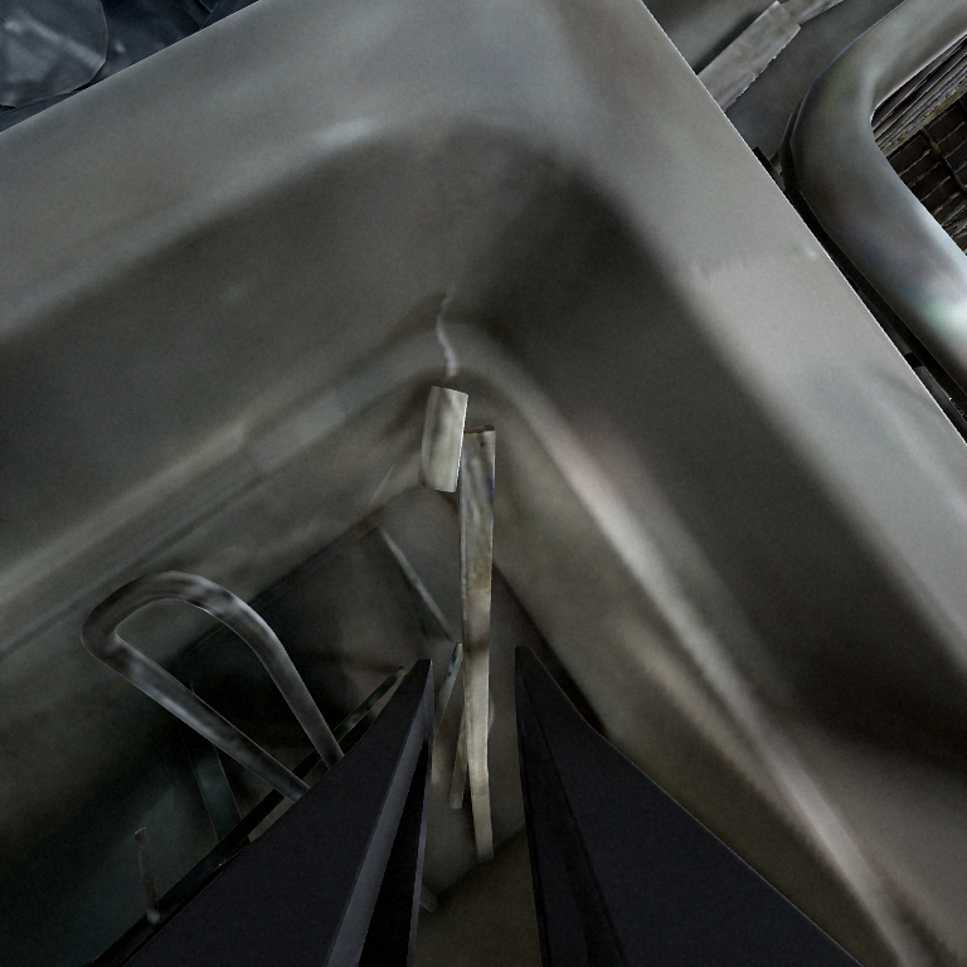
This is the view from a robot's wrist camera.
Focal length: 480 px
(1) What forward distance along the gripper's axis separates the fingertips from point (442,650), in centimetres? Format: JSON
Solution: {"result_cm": 5.8}
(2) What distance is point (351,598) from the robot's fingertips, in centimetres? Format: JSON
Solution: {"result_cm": 8.3}
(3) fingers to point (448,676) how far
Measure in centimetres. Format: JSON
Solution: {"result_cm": 7.4}
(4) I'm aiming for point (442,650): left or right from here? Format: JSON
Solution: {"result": "left"}
